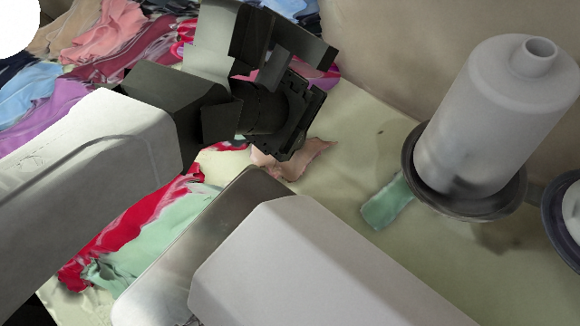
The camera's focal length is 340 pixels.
[INFO] pixel (144, 304) depth: 33.7 centimeters
[INFO] pixel (136, 40) depth: 63.1 centimeters
[INFO] pixel (189, 210) depth: 47.6 centimeters
[INFO] pixel (124, 172) depth: 20.4 centimeters
